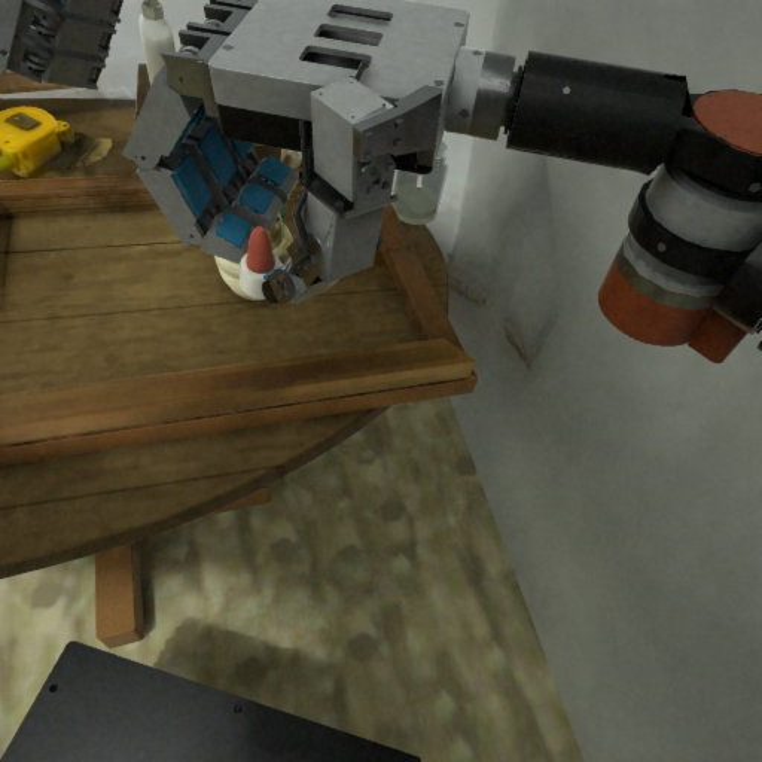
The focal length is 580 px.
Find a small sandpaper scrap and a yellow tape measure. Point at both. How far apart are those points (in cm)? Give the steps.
Small sandpaper scrap: at (90, 152), depth ~ 82.1 cm
Yellow tape measure: at (49, 139), depth ~ 77.4 cm
Gap in the image plane ~ 3.0 cm
Depth gap = 82.1 - 77.4 = 4.7 cm
Distance = sqrt(gap in the image plane**2 + depth gap**2) = sqrt(3.0**2 + 4.7**2) = 5.6 cm
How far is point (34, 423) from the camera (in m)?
0.50
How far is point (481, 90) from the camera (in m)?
0.28
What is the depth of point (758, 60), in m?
0.53
